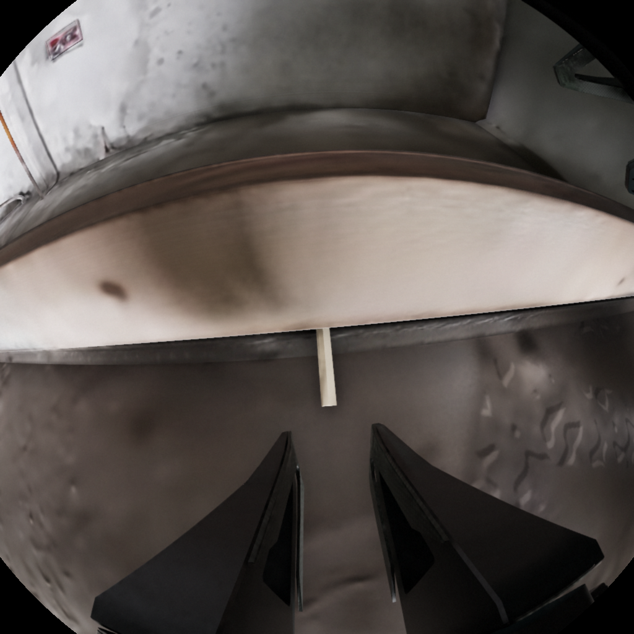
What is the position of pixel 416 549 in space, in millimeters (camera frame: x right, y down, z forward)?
(30, 70, 58)

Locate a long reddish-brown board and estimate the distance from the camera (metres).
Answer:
[458, 221], 0.097 metres

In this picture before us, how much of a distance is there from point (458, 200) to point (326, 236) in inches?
2.13

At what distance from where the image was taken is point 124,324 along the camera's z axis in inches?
5.09

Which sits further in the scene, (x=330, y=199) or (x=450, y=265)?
(x=450, y=265)

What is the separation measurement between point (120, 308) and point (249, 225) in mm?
88

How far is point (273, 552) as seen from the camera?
6.0 cm

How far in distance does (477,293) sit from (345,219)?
90 mm

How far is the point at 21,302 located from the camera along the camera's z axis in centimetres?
10.2

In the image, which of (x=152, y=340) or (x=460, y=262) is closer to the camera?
(x=460, y=262)

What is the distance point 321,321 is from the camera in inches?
5.58

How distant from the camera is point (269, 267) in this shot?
0.11m

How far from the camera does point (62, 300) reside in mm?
108

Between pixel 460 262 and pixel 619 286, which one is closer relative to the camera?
pixel 460 262

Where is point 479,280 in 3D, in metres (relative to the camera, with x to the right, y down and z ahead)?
(0.085, -0.019, 0.126)

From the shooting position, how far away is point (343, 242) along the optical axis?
0.10 m

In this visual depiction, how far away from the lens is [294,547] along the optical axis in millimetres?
66

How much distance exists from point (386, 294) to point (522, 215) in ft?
0.25
